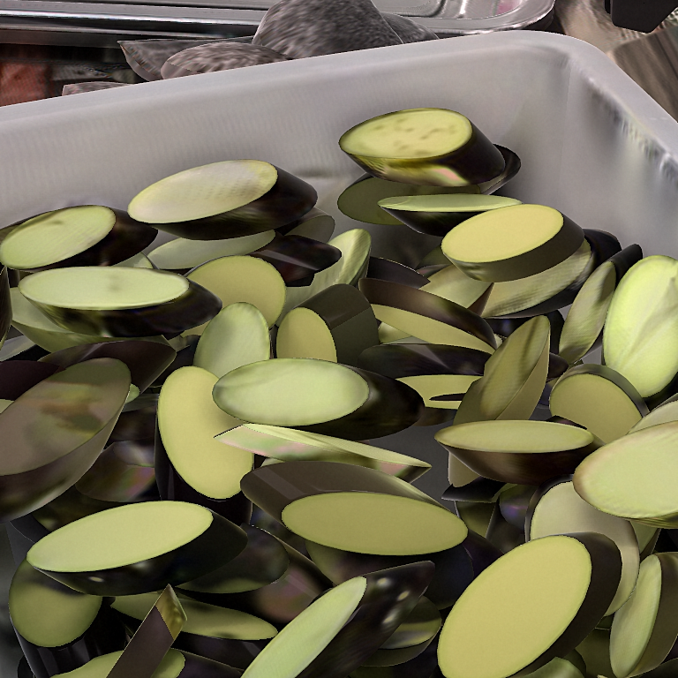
<question>Can you tell how far the point at (38, 116) is from the camera?
A) 963 millimetres
B) 576 millimetres</question>
<answer>B) 576 millimetres</answer>
<question>Depth estimate for the point at (671, 562), please.
A) 642 millimetres
B) 427 millimetres
C) 966 millimetres
D) 283 millimetres</question>
<answer>B) 427 millimetres</answer>
<question>Straight-line distance, the point at (591, 246) to the eggplant slice located at (139, 290)?
A) 136 millimetres
B) 208 millimetres</question>
<answer>A) 136 millimetres</answer>
<question>How far off is the point at (38, 116) from the point at (3, 510)?
A) 271 millimetres
B) 150 millimetres
C) 489 millimetres</question>
<answer>B) 150 millimetres</answer>
<question>Who's closer to the camera, the point at (569, 146) or the point at (3, 510)?
A) the point at (3, 510)
B) the point at (569, 146)</question>
<answer>A) the point at (3, 510)</answer>
<question>Check whether the distance from the camera to the eggplant slice located at (139, 290) exceeds 300 millimetres.
A) No
B) Yes</question>
<answer>B) Yes</answer>
<question>how much farther is the point at (249, 3) compared to the point at (545, 480)
A) 1144 millimetres
B) 646 millimetres
C) 364 millimetres
D) 2028 millimetres</question>
<answer>C) 364 millimetres</answer>
<question>What's the distance to the point at (591, 246) from the camera position?
A) 897 millimetres
B) 571 millimetres</question>
<answer>B) 571 millimetres</answer>
